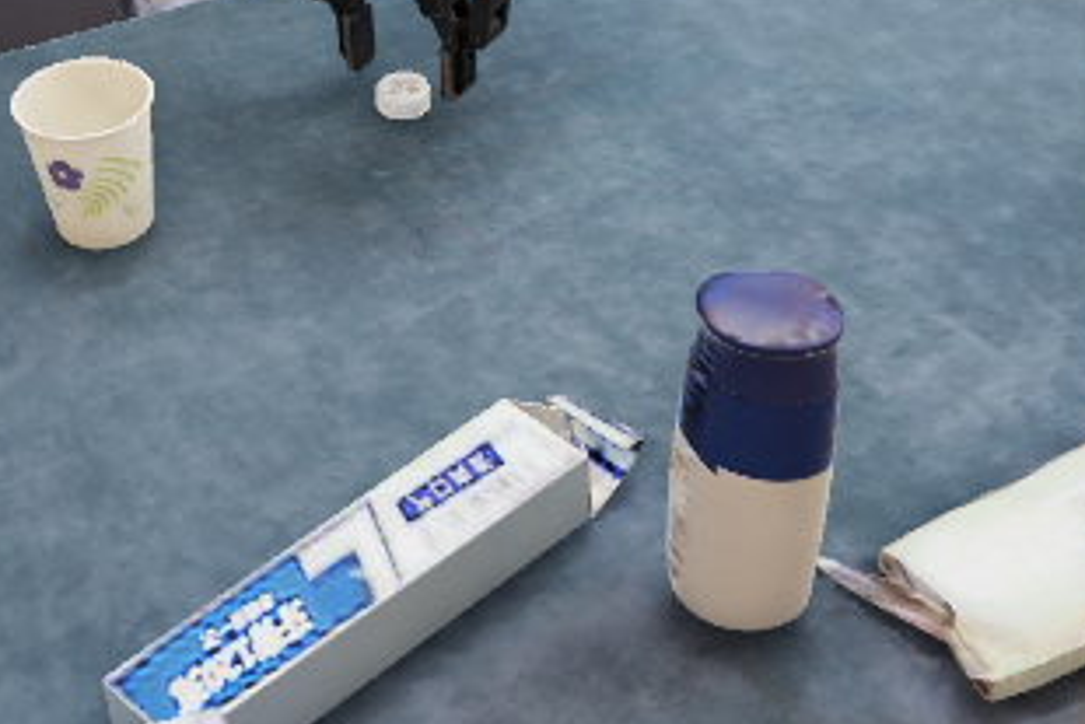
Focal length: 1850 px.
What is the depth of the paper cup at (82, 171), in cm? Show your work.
True size ≈ 10.3 cm
Endpoints: (82, 59), (82, 247)
Apparent size = 247 - 59 = 188 px
Distance from the camera = focal length * true size / apparent size = 1850 * 10.3 / 188 = 101.4 cm
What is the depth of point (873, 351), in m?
0.936
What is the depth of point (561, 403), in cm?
88.2
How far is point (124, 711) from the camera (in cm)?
74.4
